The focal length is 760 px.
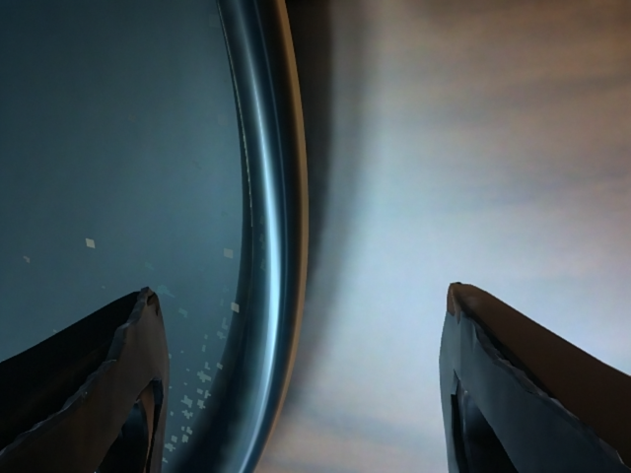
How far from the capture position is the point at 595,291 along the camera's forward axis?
0.14 metres

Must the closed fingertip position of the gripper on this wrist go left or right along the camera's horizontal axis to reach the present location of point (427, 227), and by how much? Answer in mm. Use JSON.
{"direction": "right", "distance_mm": 23}

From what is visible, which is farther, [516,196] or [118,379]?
[516,196]

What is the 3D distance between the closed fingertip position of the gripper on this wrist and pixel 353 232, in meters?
0.06

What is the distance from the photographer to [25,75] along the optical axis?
0.15 m

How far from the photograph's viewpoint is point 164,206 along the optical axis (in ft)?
0.52

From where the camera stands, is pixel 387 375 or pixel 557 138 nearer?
pixel 557 138

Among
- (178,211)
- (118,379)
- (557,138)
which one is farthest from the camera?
(178,211)

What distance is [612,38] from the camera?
0.12 metres

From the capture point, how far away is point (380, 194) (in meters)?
0.14

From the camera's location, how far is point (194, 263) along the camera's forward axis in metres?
0.16

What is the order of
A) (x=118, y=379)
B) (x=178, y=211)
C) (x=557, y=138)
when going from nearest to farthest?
1. (x=118, y=379)
2. (x=557, y=138)
3. (x=178, y=211)

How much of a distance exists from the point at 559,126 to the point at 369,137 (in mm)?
33

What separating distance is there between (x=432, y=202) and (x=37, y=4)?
0.275 ft

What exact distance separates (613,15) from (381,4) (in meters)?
0.04

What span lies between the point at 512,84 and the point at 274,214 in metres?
0.04

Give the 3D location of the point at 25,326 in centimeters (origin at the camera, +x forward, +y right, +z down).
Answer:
(19.1, -7.3, 2.3)

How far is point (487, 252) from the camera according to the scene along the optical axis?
0.472 feet

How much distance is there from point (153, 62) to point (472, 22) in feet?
0.20

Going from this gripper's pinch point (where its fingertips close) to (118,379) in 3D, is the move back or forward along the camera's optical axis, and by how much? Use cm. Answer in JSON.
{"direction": "back", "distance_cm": 2.8}

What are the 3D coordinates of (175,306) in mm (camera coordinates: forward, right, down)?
(171, -32, 16)

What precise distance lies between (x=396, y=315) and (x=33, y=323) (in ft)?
0.31

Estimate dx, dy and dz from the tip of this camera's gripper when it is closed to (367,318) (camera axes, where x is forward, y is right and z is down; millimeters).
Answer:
(64, 12, 5)

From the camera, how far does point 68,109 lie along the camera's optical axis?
15.4cm

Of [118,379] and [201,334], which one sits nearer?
[118,379]

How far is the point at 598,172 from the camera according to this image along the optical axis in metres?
0.13

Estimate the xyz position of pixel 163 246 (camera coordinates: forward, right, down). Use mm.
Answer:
(164, -33, 2)
